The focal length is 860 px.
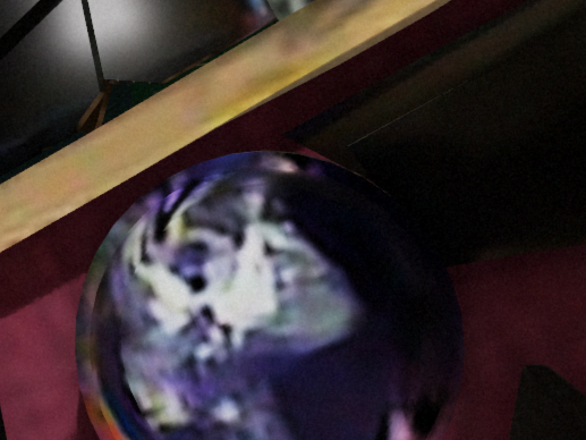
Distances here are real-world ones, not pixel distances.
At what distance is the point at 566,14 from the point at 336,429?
70 millimetres

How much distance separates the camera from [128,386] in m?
0.12

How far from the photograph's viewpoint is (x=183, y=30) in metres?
0.10

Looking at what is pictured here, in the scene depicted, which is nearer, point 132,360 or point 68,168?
point 68,168

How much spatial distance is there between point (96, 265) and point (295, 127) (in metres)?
0.04

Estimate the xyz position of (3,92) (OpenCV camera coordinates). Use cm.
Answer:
(-3.5, -1.6, 10.5)

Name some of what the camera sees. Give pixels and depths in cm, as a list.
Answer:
- wooden box (262, 64): 10.1 cm

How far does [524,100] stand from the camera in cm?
12.3

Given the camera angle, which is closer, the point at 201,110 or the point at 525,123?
the point at 201,110

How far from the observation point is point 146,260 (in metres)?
0.12

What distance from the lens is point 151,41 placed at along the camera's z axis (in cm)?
10.5

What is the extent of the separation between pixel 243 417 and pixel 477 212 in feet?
0.15

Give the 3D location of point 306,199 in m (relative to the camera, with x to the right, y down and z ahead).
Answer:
(0.002, -0.003, 0.121)

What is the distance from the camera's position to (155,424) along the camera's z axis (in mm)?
125

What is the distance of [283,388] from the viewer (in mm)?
126

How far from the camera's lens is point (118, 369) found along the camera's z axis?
123 millimetres

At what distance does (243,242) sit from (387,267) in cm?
2.1

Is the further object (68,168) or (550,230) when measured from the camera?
(550,230)
